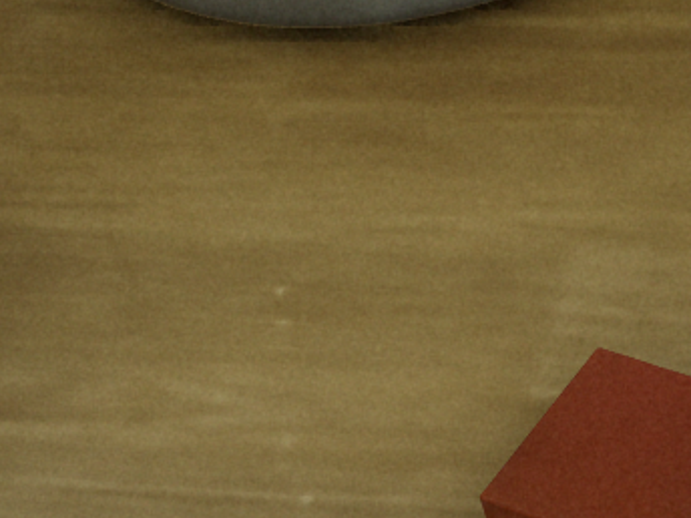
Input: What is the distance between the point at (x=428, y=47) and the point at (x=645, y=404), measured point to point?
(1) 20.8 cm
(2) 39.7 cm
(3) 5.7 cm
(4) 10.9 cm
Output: (4)
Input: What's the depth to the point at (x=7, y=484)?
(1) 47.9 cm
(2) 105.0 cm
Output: (1)
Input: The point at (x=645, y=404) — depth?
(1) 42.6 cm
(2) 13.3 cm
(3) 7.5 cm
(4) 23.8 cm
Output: (1)
